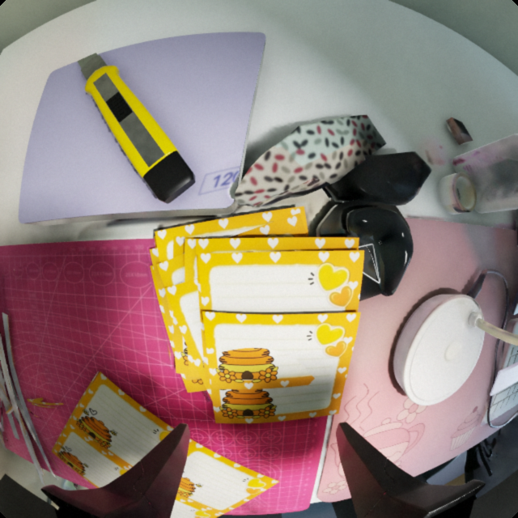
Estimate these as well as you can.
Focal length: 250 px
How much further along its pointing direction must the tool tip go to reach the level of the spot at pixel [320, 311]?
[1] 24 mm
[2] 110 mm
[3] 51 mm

[3] 51 mm

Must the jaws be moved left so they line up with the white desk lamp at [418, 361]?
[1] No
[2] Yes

[1] No

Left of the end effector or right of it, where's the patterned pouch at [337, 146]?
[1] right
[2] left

[1] right

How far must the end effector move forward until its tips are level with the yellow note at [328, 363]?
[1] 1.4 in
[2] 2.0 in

[2] 2.0 in

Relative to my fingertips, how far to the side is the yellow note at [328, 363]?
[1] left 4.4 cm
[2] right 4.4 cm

[2] right 4.4 cm

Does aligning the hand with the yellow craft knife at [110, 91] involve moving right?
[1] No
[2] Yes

[1] No

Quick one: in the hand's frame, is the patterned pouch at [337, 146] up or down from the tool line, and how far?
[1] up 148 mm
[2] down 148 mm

[1] up 148 mm

